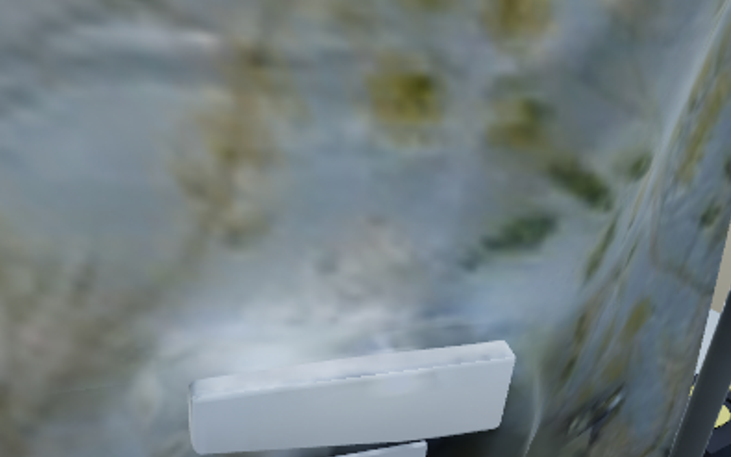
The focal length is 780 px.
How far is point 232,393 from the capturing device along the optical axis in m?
0.306

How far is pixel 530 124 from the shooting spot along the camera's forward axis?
31.6 cm

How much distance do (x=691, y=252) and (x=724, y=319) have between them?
5.5 centimetres

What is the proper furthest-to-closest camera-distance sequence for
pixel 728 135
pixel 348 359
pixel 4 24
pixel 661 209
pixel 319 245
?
1. pixel 728 135
2. pixel 661 209
3. pixel 348 359
4. pixel 319 245
5. pixel 4 24

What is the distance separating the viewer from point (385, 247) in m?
0.316

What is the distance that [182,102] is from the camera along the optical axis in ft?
0.911

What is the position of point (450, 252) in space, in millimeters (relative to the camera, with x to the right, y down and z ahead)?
(36, 10, 325)

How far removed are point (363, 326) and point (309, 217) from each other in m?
0.055

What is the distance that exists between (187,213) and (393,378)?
10.8cm

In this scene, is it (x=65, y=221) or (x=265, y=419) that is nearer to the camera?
(x=65, y=221)

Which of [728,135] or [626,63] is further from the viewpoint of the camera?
[728,135]

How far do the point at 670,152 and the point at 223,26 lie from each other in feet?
0.823

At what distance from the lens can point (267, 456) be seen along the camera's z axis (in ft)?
1.068

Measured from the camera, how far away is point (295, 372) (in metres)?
0.319

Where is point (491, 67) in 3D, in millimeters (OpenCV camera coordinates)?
(49, -63, 303)

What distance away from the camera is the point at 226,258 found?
0.301 metres

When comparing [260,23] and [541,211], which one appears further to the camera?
[541,211]

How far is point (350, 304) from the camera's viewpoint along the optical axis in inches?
12.64

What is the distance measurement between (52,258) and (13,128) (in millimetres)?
46

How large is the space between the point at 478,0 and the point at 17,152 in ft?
0.559

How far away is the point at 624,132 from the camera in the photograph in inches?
12.96

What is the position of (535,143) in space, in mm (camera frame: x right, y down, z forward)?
(70, -35, 319)

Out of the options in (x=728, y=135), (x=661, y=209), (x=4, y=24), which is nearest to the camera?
(x=4, y=24)
